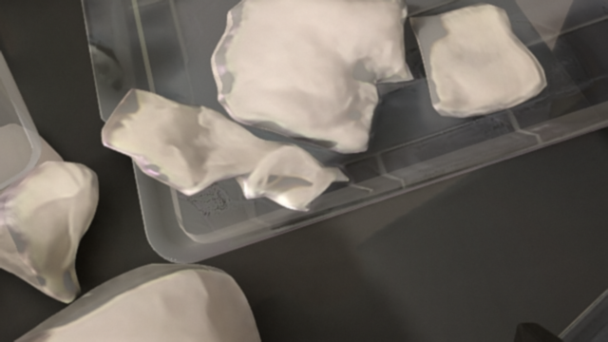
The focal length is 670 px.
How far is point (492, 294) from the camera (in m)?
0.35
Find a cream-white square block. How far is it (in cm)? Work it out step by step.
Pixel: (487, 61)
Edge pixels: (425, 72), (524, 45)
Size in the image = √((524 - 425)² + (72 - 45)²) = 103 px
Real size ≈ 5.6 cm
Depth = focal length · real size / size in the image = 670 · 5.6 / 103 = 36.4 cm
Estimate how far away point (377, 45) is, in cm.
37.0
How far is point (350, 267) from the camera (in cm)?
36.9
